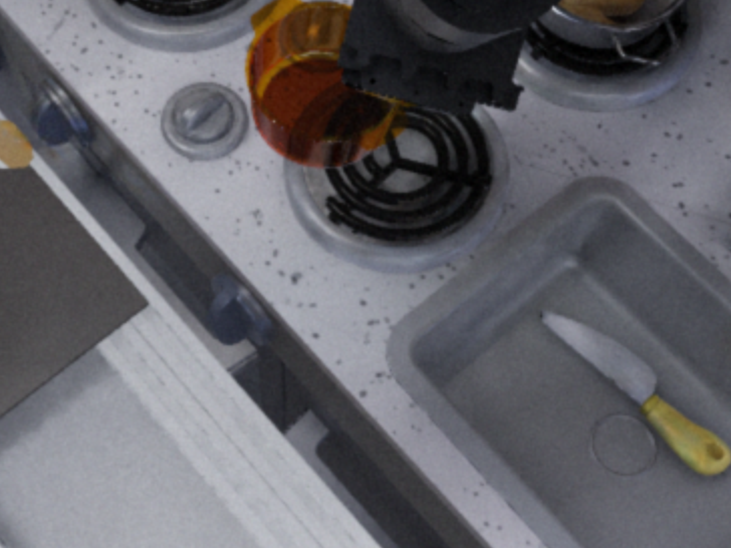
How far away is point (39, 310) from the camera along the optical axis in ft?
1.466

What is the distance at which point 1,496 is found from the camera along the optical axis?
0.431 meters

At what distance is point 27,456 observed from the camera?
44.0cm

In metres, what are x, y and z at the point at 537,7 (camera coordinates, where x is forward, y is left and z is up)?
(0.312, -0.053, 0.084)

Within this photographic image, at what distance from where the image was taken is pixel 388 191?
21.61 inches

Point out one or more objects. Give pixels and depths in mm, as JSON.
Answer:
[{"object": "knife", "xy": [637, 372], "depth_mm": 604}, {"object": "panel knob", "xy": [233, 324], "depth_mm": 588}]

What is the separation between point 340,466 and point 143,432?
0.878ft

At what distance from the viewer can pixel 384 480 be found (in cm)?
60.6

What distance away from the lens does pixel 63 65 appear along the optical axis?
0.590 m

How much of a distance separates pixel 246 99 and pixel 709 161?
281mm

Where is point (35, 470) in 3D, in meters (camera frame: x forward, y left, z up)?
(0.438, 0.159, -0.095)

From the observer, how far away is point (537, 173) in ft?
1.909

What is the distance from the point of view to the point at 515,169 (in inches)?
22.92

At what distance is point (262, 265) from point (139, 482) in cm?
15.6

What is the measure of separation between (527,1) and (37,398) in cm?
29.5
